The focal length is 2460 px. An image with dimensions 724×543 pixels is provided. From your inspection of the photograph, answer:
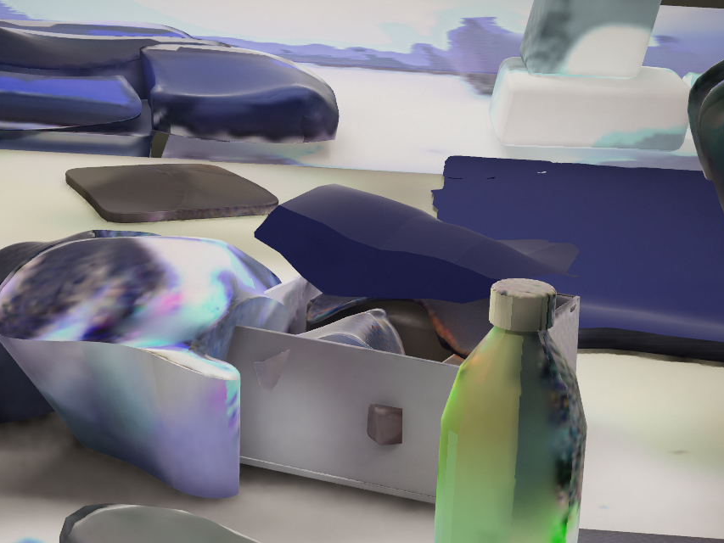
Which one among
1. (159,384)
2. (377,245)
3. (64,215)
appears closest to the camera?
(159,384)

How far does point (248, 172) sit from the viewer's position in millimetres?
2084

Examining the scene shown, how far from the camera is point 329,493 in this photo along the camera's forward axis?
1374mm

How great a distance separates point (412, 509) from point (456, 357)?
0.10 meters

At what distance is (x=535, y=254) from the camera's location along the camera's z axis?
156.2cm

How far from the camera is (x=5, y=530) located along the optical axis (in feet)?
4.25

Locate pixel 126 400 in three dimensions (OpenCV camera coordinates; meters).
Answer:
(-0.130, 0.072, 1.358)

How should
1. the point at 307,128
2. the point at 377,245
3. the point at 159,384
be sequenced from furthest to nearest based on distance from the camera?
the point at 307,128 > the point at 377,245 > the point at 159,384

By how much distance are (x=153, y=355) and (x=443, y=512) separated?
0.21 meters

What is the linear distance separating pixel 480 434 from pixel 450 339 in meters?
0.28

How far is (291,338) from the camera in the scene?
1.38 m

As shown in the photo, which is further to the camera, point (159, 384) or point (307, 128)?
point (307, 128)

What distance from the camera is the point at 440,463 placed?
117.9 cm

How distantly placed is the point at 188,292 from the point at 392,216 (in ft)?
0.59

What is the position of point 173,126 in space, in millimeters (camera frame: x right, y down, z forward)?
(-226, -174, 2953)

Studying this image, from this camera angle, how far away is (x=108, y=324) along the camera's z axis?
137.9 centimetres

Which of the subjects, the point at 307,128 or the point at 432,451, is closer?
the point at 432,451

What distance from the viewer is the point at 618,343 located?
5.418 ft

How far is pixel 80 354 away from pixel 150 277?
0.08 metres

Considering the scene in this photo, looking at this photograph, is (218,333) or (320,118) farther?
(320,118)

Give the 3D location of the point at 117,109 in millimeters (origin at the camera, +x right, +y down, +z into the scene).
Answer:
(-302, -200, 3035)

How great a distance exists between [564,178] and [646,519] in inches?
30.69

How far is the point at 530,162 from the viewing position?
216.1 cm
